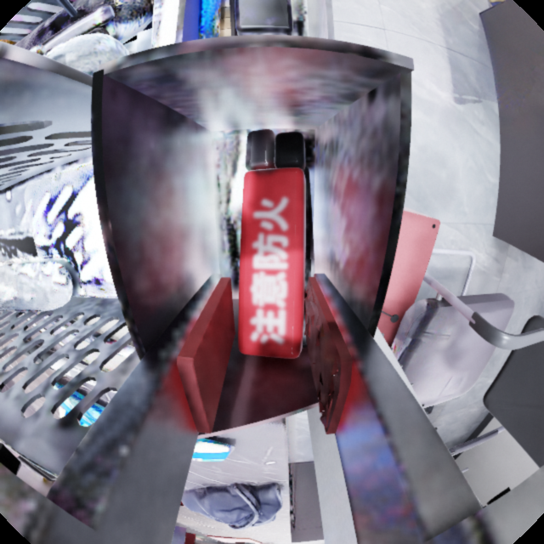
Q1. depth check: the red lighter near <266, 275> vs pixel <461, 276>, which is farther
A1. Pixel <461, 276>

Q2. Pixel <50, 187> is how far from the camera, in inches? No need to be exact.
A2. 3in

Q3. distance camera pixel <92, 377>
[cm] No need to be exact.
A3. 7cm

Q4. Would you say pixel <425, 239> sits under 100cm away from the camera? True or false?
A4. True

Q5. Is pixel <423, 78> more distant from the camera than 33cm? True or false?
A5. True

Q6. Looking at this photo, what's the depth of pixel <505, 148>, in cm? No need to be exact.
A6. 69cm

